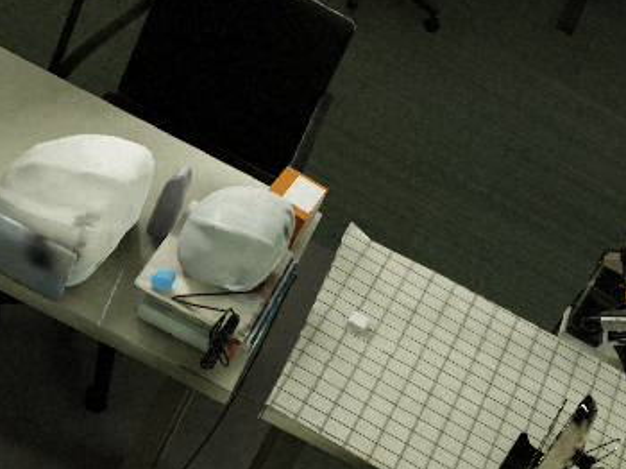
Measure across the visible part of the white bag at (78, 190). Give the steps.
Actual size ≈ 21.6 cm
Edge pixels: (35, 147), (123, 234)
Size in pixels = √((123 - 35)² + (234 - 147)²) = 124 px
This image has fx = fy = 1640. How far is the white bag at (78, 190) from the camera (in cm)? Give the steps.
Distance from the camera = focal length × actual size / size in pixels = 1640 × 21.6 / 124 = 285.7 cm
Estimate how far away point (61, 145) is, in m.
2.801
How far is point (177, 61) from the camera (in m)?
3.744
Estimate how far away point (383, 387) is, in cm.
294.7
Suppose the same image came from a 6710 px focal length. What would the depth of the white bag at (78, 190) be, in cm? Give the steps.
Distance from the camera = focal length × actual size / size in pixels = 6710 × 21.6 / 124 = 1168.8 cm
